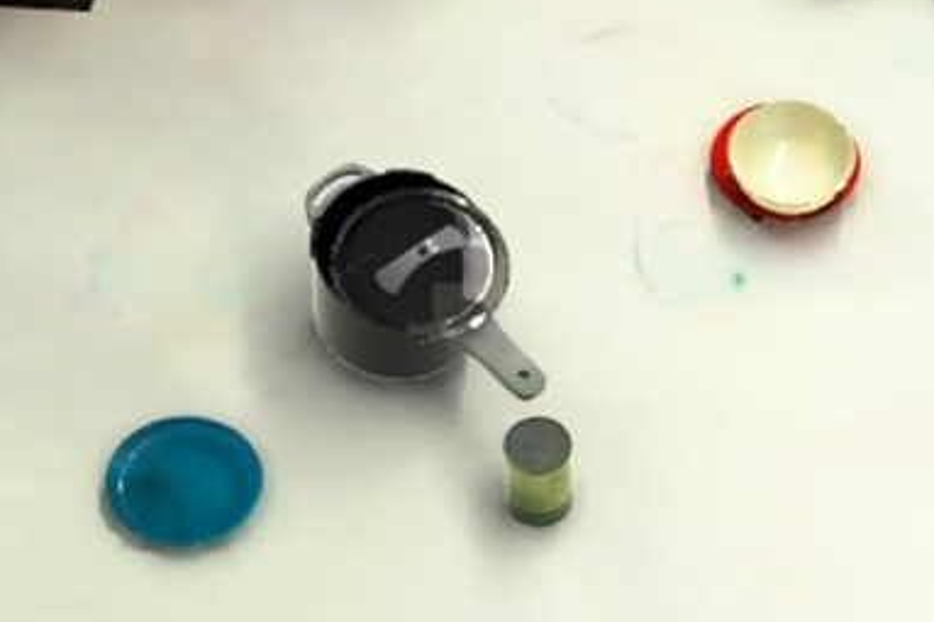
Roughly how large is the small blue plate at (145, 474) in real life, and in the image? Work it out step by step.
True span ~ 9.9 cm
Edge pixels: (105, 481), (262, 481)
Apparent span = 262 - 105 = 157 px
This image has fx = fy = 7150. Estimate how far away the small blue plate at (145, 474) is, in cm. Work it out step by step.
Distance from the camera = focal length * true span / apparent span = 7150 * 9.9 / 157 = 450.9 cm
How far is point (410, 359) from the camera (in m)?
4.510
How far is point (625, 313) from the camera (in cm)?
457.4
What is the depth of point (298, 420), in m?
4.533
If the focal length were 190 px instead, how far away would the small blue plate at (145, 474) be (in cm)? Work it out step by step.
Distance from the camera = focal length * true span / apparent span = 190 * 9.9 / 157 = 12.0 cm
